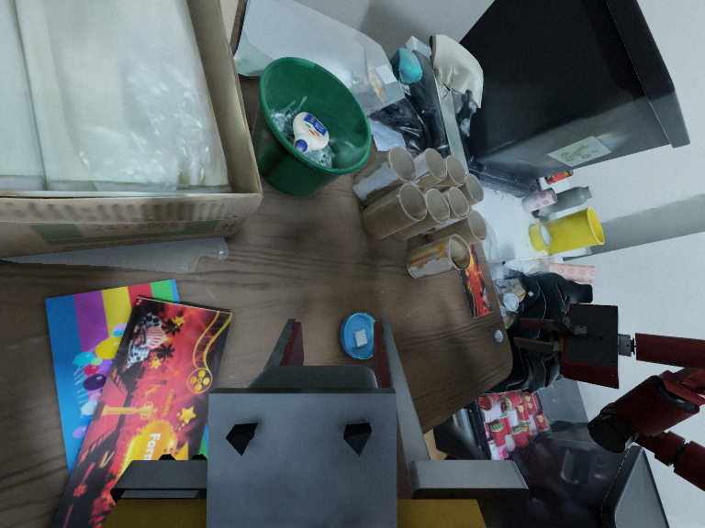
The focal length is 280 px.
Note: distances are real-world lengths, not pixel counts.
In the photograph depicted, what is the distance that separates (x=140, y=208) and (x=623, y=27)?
0.806 meters

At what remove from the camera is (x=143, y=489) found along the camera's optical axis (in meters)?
0.061

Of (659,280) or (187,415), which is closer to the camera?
(187,415)

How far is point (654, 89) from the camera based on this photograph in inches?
18.86

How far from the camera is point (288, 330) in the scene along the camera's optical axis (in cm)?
12.5

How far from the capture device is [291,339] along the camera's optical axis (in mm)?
120

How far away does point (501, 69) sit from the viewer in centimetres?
68.8

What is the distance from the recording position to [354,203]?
487 mm

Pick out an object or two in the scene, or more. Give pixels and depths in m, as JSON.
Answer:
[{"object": "green bucket", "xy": [332, 104], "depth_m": 0.405}, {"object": "blue plastic lid", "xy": [363, 322], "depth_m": 0.434}, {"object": "white glue bottle", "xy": [305, 123], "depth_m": 0.370}]

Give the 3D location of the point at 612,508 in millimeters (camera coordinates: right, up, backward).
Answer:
(834, -784, -887)

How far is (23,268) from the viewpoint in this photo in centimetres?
24.0

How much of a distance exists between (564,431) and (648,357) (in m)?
1.421

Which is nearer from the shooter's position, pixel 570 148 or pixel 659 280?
pixel 570 148

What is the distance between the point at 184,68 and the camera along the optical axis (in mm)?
251

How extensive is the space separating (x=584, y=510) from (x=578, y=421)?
58.5 cm

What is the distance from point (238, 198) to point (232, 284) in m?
0.138

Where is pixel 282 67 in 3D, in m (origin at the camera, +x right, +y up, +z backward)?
(-0.086, 0.240, -0.337)
